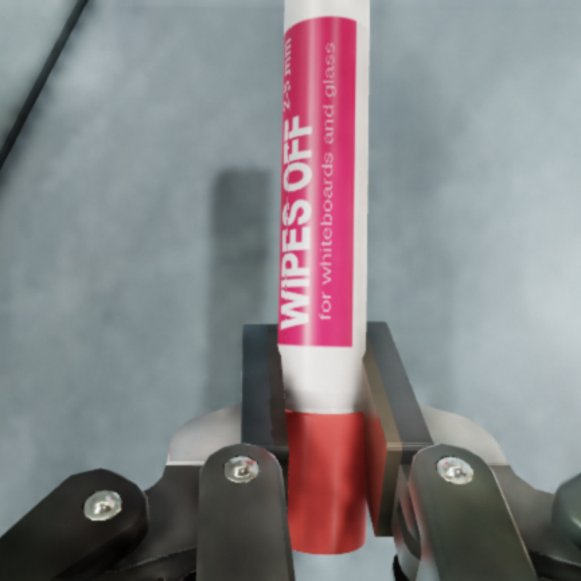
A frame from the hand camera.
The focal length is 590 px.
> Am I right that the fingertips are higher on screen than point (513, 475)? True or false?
True
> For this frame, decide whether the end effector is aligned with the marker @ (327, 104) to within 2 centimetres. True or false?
False
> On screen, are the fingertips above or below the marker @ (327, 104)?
Below
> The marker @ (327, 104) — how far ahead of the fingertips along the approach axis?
About 8 millimetres
